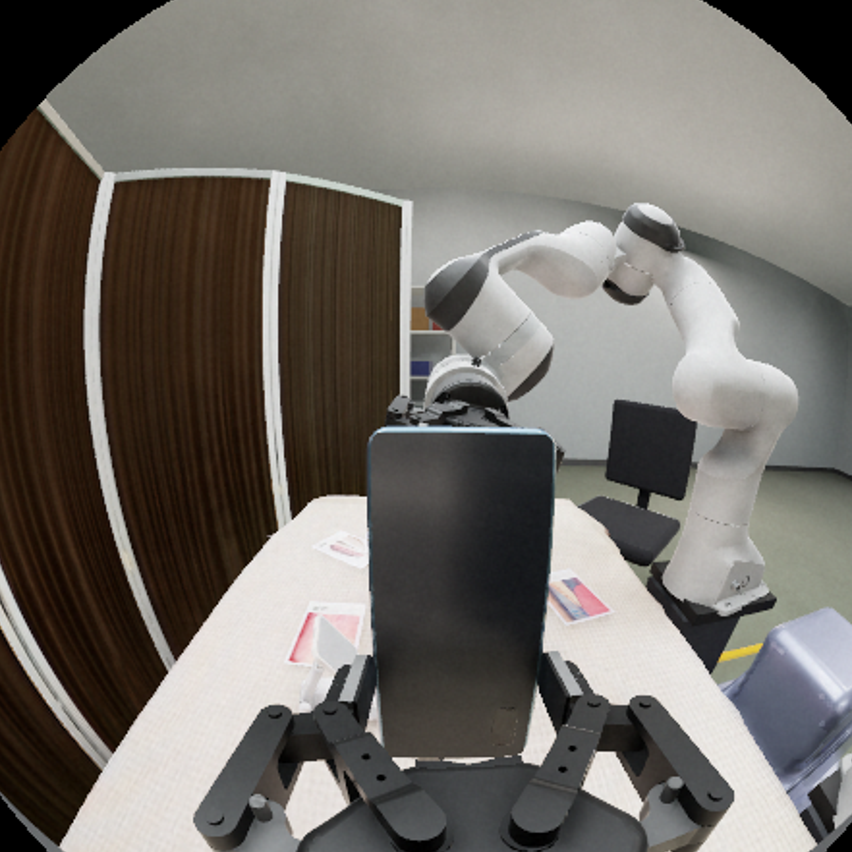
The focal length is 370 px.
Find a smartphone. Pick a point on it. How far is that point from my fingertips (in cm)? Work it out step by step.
Where the fingertips would meet: pixel (457, 670), depth ≈ 15.1 cm
Smartphone: pixel (445, 650), depth ≈ 14.5 cm
Ahead = object depth - fingertip depth = 14.5 - 15.1 = -0.6 cm
Right of the fingertips ≈ -0.6 cm
Down from the fingertips ≈ -1.4 cm
Straight-line distance = √(ahead² + right² + down²) = √((-0.6)² + (-0.6)² + (-1.4)²) = 1.6 cm
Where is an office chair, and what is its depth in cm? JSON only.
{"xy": [634, 462], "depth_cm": 155.7}
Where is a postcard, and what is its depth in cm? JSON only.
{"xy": [576, 592], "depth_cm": 56.4}
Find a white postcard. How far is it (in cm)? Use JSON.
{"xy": [352, 547], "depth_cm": 71.1}
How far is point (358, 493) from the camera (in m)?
1.39
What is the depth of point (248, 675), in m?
0.38
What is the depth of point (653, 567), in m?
0.60
